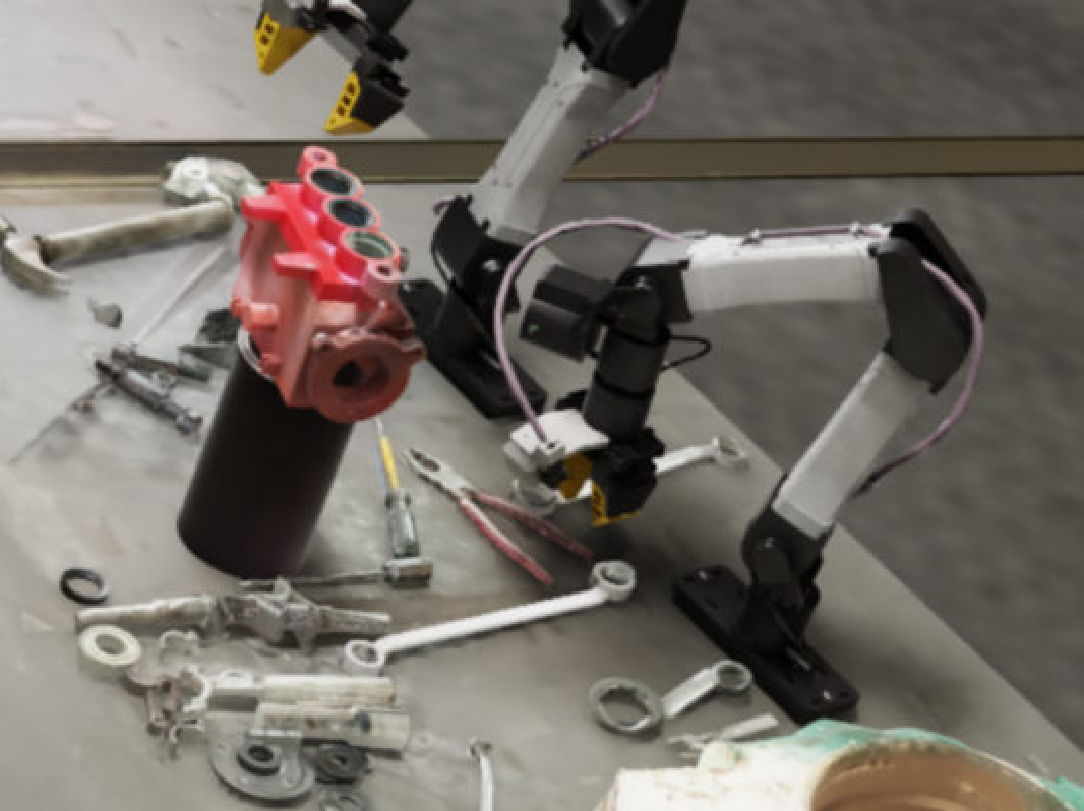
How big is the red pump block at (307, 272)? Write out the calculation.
Real span: about 21.0 cm
Edges: (256, 195), (394, 402)
Span in pixels = sqrt((394 - 256)^2 + (402 - 195)^2) = 249 px
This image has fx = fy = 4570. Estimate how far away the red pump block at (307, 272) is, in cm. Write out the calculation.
Depth = focal length * real span / span in pixels = 4570 * 21.0 / 249 = 385.4 cm
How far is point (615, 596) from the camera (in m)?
4.110
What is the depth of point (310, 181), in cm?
385.1
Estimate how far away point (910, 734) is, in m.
3.837
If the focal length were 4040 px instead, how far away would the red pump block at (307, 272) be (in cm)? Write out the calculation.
Depth = focal length * real span / span in pixels = 4040 * 21.0 / 249 = 340.7 cm
